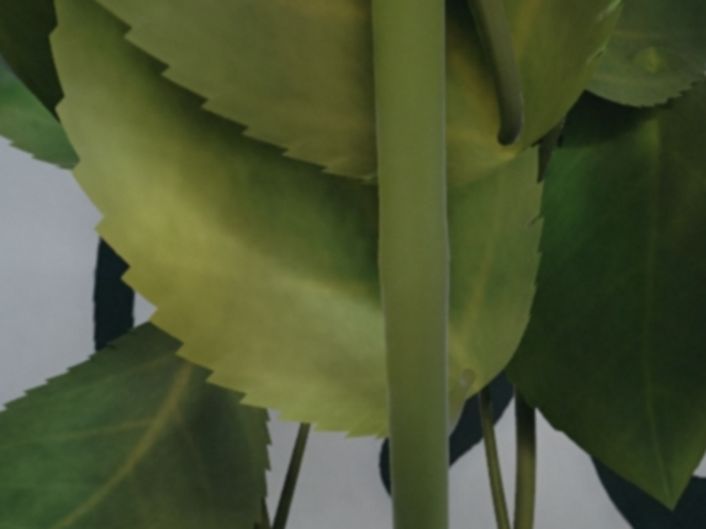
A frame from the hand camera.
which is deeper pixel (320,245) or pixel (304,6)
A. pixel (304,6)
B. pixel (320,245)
B
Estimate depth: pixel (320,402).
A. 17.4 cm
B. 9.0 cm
B
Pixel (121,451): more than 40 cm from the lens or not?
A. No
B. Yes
A
